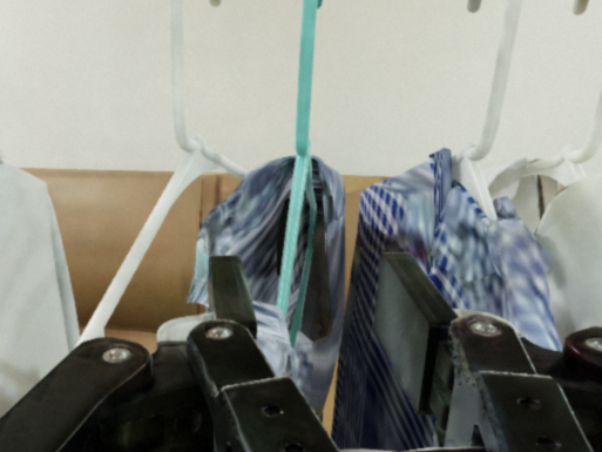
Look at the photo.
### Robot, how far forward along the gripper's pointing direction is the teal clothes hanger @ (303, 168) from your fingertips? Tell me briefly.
Approximately 18.9cm.

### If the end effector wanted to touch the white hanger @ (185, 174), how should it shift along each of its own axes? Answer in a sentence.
Go 2.8cm left, 2.5cm down and 19.2cm forward.

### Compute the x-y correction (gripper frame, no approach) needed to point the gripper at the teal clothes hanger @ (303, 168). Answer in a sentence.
Go 3.1cm right and 2.2cm down.

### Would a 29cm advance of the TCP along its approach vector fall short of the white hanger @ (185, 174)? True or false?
False.

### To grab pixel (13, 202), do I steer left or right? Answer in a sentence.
Pretty sure it's left.

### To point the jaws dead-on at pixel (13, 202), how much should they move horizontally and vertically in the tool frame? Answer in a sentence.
The gripper should go 14.6cm left and 7.6cm down.

